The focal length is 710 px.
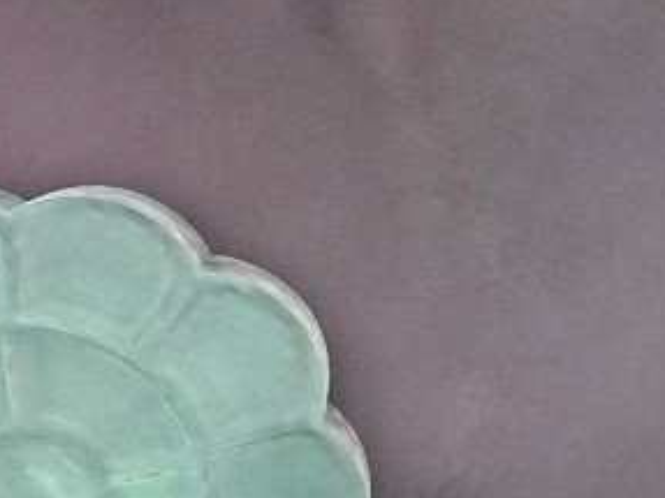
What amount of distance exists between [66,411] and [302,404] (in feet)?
0.207

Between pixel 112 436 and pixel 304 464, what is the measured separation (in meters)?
0.052

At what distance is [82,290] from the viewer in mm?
188

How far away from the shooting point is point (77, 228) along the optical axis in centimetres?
18.1

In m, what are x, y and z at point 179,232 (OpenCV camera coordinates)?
(-0.038, -0.004, 0.180)

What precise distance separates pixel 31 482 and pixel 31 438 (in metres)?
0.016

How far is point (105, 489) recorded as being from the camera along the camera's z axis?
194 millimetres

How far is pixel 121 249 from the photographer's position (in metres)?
0.184

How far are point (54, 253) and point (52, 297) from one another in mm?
12

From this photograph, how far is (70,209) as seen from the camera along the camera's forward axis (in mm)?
176

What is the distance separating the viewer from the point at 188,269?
7.01 inches

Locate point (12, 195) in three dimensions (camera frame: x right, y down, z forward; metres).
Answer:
(-0.084, -0.014, 0.188)

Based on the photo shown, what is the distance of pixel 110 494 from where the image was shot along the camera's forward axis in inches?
7.71

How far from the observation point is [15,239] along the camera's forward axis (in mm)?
178

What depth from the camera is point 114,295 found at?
0.617 feet

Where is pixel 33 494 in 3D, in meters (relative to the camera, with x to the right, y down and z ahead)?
(-0.081, 0.066, 0.198)
